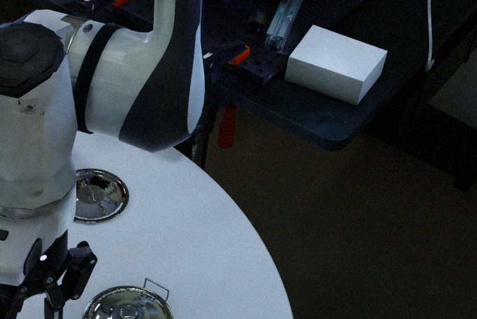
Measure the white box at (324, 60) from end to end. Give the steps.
Real size ≈ 12.2 cm
Edge pixels: (293, 50), (376, 79)
Size in pixels = √((376 - 293)² + (79 - 50)²) = 88 px
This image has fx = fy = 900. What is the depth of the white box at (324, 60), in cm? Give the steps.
Distance = focal length · real size / size in pixels = 900 · 12.2 / 88 = 124.8 cm
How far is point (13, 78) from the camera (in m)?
0.665
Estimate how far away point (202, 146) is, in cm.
124.9
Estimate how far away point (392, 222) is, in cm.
226.0
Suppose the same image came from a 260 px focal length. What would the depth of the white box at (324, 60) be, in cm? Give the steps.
Distance = focal length · real size / size in pixels = 260 · 12.2 / 88 = 36.0 cm
